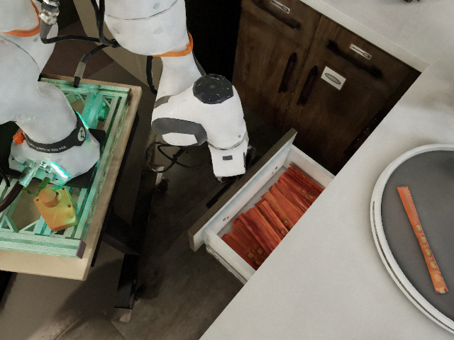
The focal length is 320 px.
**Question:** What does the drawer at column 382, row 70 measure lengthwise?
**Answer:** 35.3 cm end to end.

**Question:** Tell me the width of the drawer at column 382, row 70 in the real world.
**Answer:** Close to 14.7 cm.

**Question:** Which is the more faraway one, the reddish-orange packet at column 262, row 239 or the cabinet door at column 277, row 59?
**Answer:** I'd go with the cabinet door.

